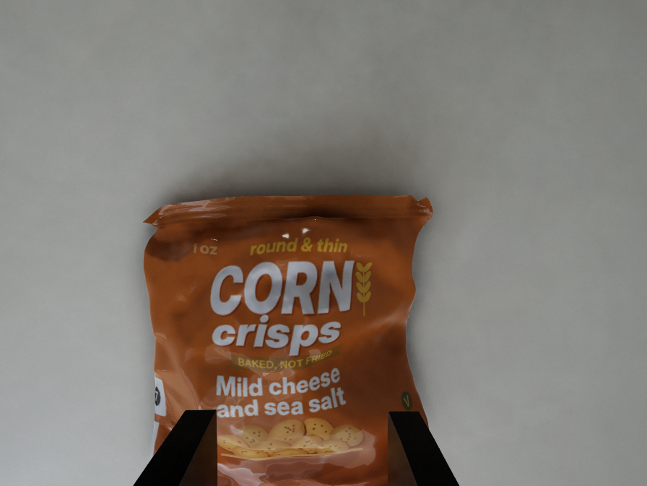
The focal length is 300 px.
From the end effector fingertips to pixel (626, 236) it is 0.21 metres.
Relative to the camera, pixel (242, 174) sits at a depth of 0.16 metres.
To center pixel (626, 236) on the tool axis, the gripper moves 0.18 metres right and 0.04 metres up.
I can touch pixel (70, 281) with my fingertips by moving 0.13 metres left, 0.02 metres up and 0.09 metres forward.
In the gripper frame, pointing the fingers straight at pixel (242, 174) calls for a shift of 0.03 metres left and 0.07 metres up.
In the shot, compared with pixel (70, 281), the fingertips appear lower.
